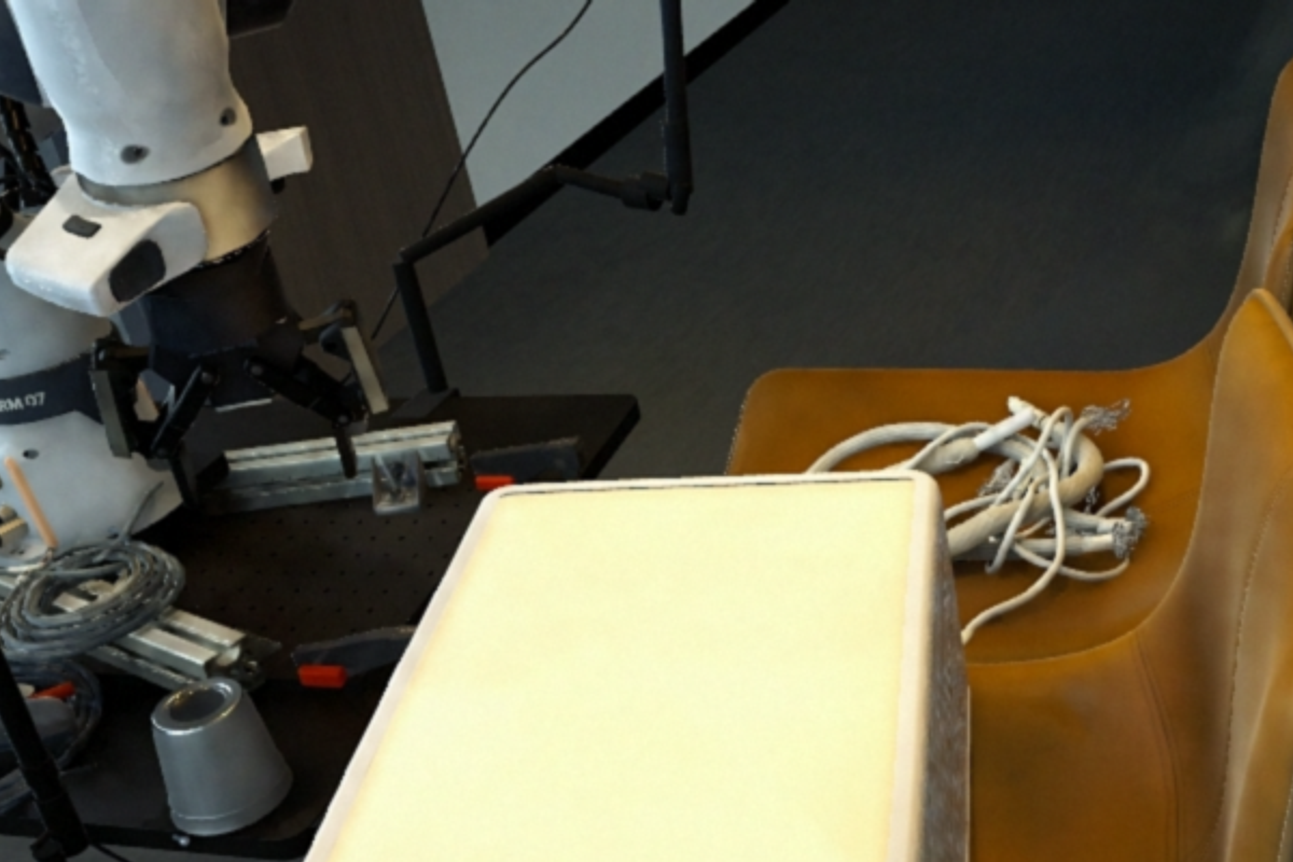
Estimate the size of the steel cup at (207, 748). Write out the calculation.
Actual span: about 9.5 cm
Opposite edges: (178, 689), (246, 825)
Span in the image = sqrt((246 - 178)^2 + (825 - 689)^2) = 152 px
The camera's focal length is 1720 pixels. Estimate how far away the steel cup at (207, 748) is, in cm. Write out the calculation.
Depth = focal length * actual span / span in the image = 1720 * 9.5 / 152 = 107.5 cm
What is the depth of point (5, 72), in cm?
80.8
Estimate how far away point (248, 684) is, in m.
1.183
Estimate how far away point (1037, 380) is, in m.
1.420
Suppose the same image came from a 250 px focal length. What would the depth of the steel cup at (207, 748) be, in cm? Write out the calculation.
Depth = focal length * actual span / span in the image = 250 * 9.5 / 152 = 15.6 cm
